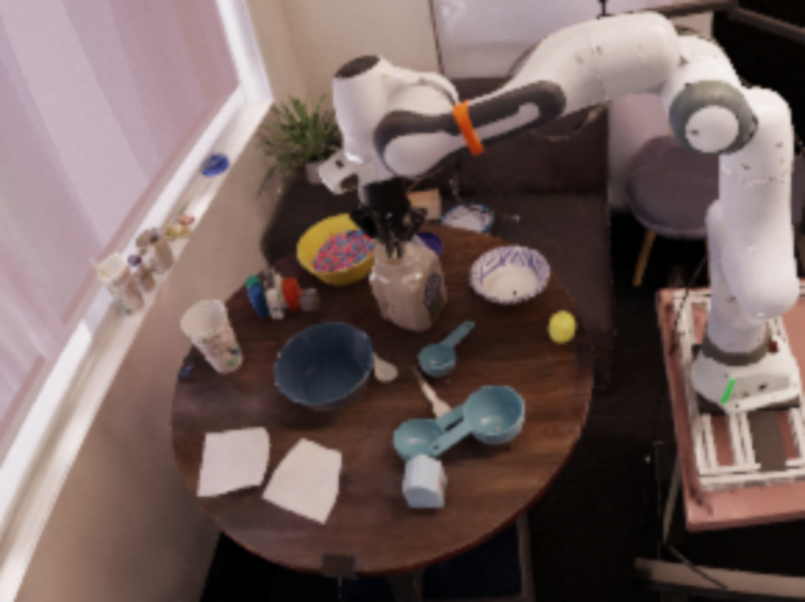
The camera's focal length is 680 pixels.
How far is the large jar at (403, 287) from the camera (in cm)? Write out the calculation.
Physical span: about 12.6 cm
Edges: (374, 294), (443, 278)
Span in the image = sqrt((443 - 374)^2 + (294 - 278)^2) = 71 px
Depth = focal length * physical span / span in the image = 680 * 12.6 / 71 = 120.7 cm
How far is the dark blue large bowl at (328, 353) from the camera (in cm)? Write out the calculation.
Physical span: about 16.9 cm
Edges: (274, 366), (371, 366)
Span in the image = 371 - 274 = 97 px
Depth = focal length * physical span / span in the image = 680 * 16.9 / 97 = 118.5 cm
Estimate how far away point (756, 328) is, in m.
1.11
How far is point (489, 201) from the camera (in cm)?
258.1
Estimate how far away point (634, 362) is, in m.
2.38
